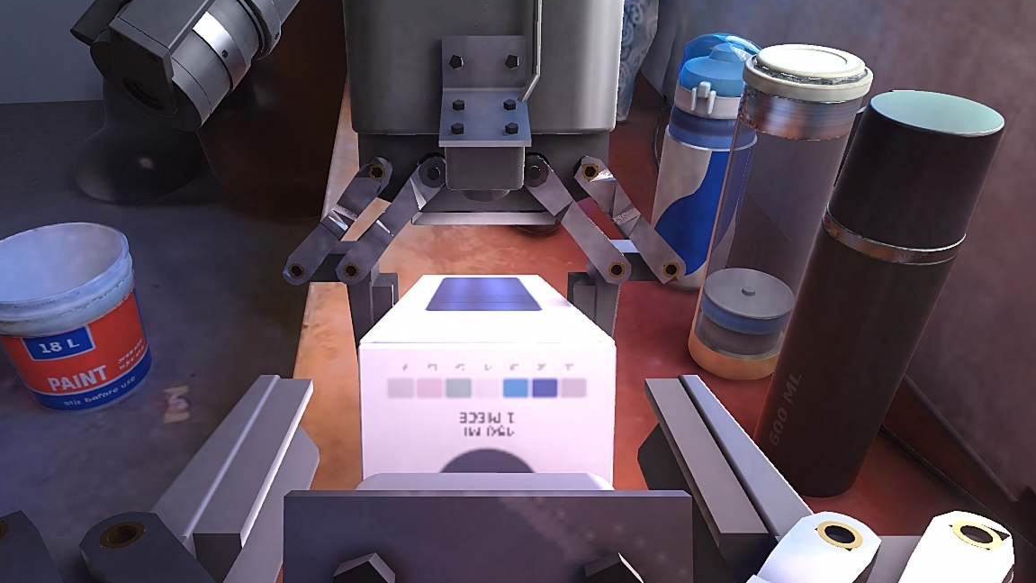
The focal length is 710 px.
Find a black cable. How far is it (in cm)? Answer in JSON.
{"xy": [914, 455], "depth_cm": 46.6}
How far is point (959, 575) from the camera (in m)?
0.097
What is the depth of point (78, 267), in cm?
155.0
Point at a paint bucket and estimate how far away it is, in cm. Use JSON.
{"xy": [50, 322], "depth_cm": 131.5}
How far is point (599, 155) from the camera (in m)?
0.252
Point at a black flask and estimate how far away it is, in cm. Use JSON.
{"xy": [830, 424], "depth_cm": 40.8}
